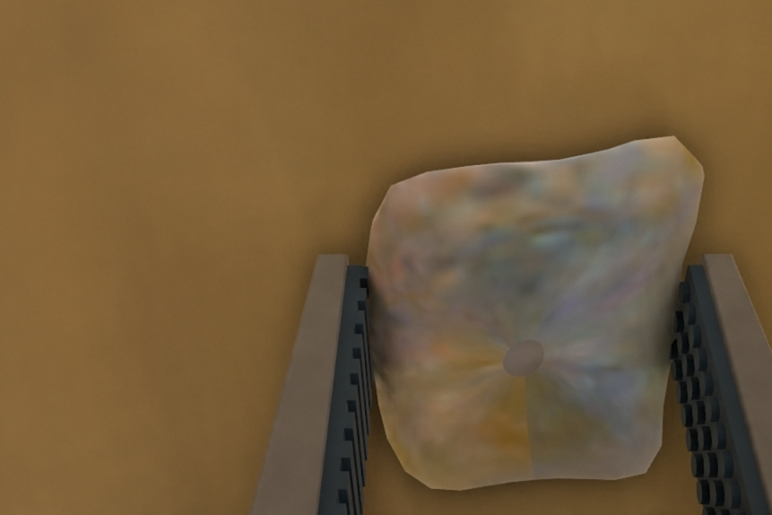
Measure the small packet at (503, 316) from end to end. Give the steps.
Real size ≈ 4.4 cm
Edges: (369, 326), (678, 305)
Size in pixels = sqrt((678 - 369)^2 + (326 - 305)^2) = 310 px
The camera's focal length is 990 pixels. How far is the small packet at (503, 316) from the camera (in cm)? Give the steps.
Distance = focal length * real size / size in pixels = 990 * 4.4 / 310 = 14.1 cm
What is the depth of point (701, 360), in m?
0.130
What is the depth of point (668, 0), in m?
0.150
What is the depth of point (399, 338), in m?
0.138
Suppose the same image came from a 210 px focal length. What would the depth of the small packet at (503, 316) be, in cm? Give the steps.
Distance = focal length * real size / size in pixels = 210 * 4.4 / 310 = 3.0 cm
